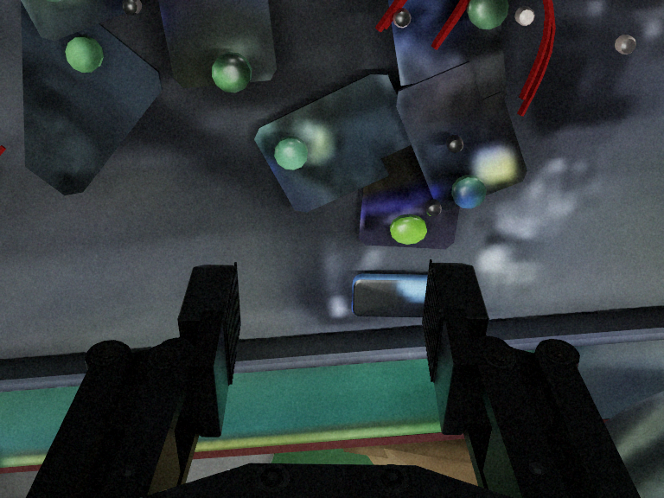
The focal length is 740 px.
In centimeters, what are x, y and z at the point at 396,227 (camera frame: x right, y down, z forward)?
(1.7, -0.5, 19.1)

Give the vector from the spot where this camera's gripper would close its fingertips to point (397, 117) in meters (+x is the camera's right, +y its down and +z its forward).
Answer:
(0.016, -0.040, 0.025)

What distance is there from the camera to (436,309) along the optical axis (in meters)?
0.14

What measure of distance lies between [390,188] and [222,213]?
1.75 inches

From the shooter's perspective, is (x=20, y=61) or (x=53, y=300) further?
(x=53, y=300)

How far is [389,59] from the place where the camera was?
17.6 centimetres

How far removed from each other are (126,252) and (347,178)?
0.209 ft

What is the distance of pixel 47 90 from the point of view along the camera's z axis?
17.9 centimetres

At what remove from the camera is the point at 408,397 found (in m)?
0.23

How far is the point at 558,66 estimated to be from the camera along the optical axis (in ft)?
0.58

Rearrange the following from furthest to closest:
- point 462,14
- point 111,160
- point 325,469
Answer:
point 111,160 > point 462,14 > point 325,469

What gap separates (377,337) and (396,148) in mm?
56

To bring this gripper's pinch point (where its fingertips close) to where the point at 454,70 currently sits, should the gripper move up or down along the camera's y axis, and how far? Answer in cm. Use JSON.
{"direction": "up", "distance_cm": 5.0}

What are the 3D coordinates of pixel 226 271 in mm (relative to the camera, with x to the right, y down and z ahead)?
(-21, 4, 145)

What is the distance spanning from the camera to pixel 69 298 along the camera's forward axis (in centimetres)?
20.6

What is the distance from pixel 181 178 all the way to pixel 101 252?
3.2 cm

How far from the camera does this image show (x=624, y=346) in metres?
0.22

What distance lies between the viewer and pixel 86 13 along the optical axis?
0.548 feet

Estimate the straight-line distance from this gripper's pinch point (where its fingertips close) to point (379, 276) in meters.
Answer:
0.05

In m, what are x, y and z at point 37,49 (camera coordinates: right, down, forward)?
(-0.070, -0.047, 0.175)

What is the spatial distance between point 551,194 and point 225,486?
0.12 metres

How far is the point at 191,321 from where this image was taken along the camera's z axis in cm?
13.4

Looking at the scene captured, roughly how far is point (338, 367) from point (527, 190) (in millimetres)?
79

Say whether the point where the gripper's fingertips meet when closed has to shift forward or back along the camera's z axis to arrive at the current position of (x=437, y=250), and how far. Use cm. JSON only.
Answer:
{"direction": "forward", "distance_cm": 4.6}

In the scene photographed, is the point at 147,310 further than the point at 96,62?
Yes

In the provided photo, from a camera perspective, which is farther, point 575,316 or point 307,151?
point 575,316

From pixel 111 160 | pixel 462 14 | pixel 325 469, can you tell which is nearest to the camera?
pixel 325 469
